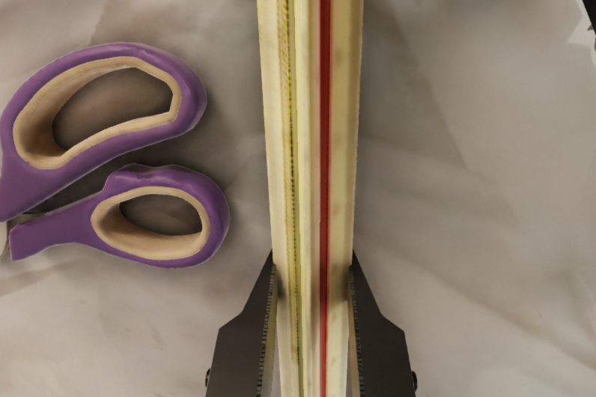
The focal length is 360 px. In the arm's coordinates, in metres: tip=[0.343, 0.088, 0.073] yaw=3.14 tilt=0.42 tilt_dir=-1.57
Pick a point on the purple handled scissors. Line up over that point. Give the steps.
Purple handled scissors: pixel (28, 168)
Spot straight below the gripper: (313, 230)
Offset right in the picture ≈ -0.092 m
Offset up in the picture ≈ 0.030 m
Picture right, in the arm's axes = (cos(yaw), sin(yaw)) = (cos(3.14), sin(3.14)) = (-1.000, 0.002)
Picture up, in the arm's axes = (-sin(yaw), cos(yaw)) = (-0.002, -1.000)
Move = offset right · picture right + offset up · picture up = -0.092 · (-1.000, 0.002) + 0.030 · (-0.002, -1.000) = (0.092, -0.030) m
Target = tip + move = (0.343, 0.088) + (0.092, -0.030) = (0.435, 0.058) m
Distance to move = √(0.092² + (-0.030)²) = 0.097 m
Lined up already (within 0.02 m)? 0.097 ≥ 0.02, so no
